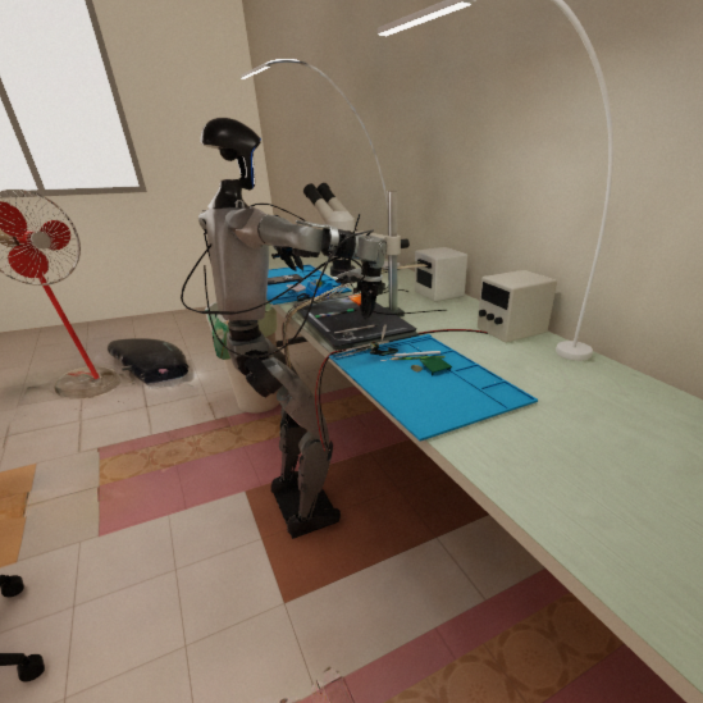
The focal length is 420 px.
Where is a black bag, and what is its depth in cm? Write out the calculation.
Location: (167, 355)
Edge pixels: (121, 362), (186, 362)
Size in the image = 186 - 121 = 65 px
Actual size ≈ 37.5 cm
Depth = focal length × actual size / size in the image = 420 × 37.5 / 65 = 242.3 cm
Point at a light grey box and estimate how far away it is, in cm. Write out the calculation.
Location: (443, 281)
Edge pixels: (441, 247), (441, 300)
Size in the image = 300 - 247 = 53 px
Actual size ≈ 19.3 cm
Depth = focal length × actual size / size in the image = 420 × 19.3 / 53 = 152.9 cm
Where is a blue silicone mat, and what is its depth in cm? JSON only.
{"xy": [470, 384], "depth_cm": 95.6}
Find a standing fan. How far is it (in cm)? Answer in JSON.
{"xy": [31, 266], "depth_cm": 190.3}
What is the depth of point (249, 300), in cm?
115.9
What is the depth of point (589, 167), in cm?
101.8
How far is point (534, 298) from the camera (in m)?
1.138
